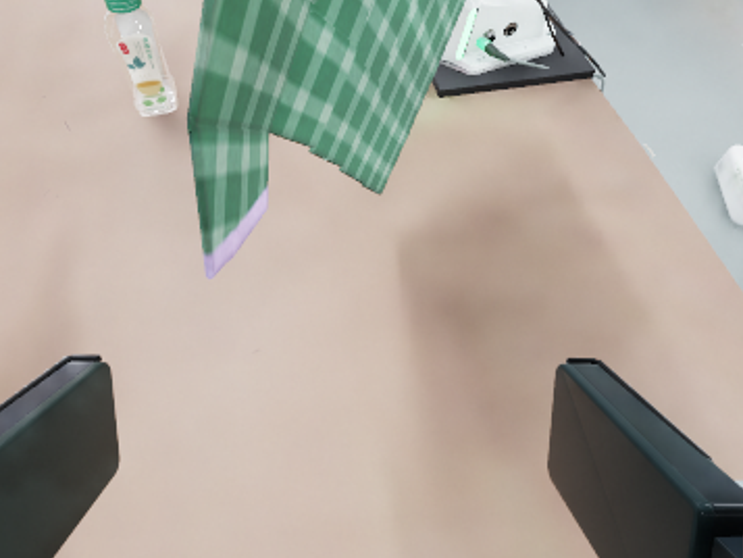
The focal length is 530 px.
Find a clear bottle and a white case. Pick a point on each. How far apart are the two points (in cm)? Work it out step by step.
Clear bottle: at (146, 69), depth ≈ 69.4 cm
White case: at (741, 169), depth ≈ 156.7 cm
Difference in the image plane ≈ 141.4 cm
Depth difference = 156.7 - 69.4 = 87.3 cm
Distance = √(difference in the image plane² + depth difference²) = √(141.4² + 87.3²) = 166.2 cm
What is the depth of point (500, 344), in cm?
56.9
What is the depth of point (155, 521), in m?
0.470
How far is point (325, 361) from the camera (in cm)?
55.5
